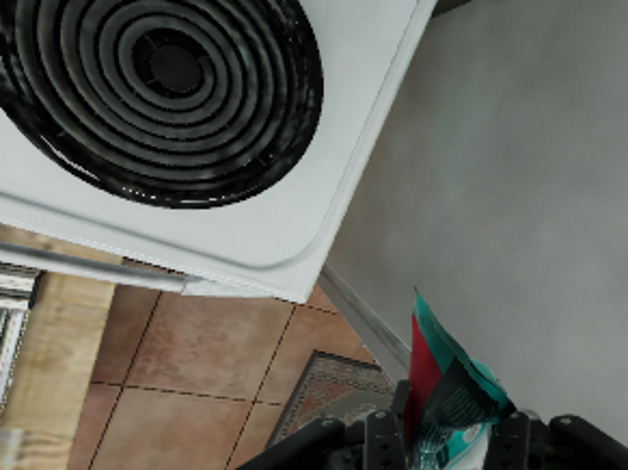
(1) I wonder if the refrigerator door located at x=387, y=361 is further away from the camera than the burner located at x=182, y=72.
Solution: Yep
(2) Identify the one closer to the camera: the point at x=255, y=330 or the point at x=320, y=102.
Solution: point at x=320, y=102
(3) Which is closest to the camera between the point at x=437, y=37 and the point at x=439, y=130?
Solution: point at x=439, y=130
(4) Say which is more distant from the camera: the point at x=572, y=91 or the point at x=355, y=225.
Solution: point at x=355, y=225
